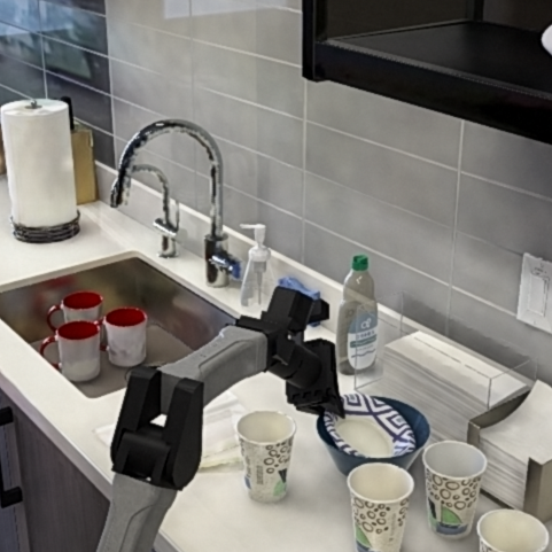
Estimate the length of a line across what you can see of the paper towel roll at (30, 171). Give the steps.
True size: about 15.7 cm
Opposite edges: (6, 174), (73, 168)
Apparent size = sqrt((73 - 6)^2 + (174 - 168)^2) = 67 px
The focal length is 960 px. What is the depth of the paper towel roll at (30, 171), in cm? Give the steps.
Distance = focal length * true size / apparent size = 960 * 15.7 / 67 = 225.0 cm
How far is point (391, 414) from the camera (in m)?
1.547
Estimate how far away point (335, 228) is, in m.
1.871
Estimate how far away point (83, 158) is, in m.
2.584
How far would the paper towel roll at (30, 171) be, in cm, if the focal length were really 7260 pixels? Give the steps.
Distance = focal length * true size / apparent size = 7260 * 15.7 / 67 = 1701.2 cm
